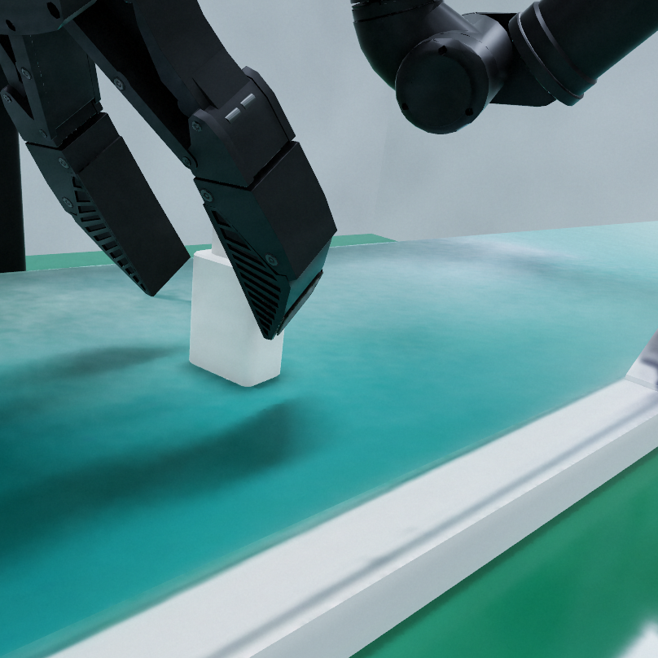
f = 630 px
nearer the camera? the spot at column 250, row 230 or the spot at column 160, row 237

the spot at column 250, row 230

nearer the camera? the spot at column 317, row 212 or the spot at column 465, row 117

the spot at column 317, row 212

nearer the camera? the spot at column 497, row 53 or the spot at column 269, row 347

the spot at column 269, row 347

Report the depth value at the spot at column 480, row 85.

20.2 in

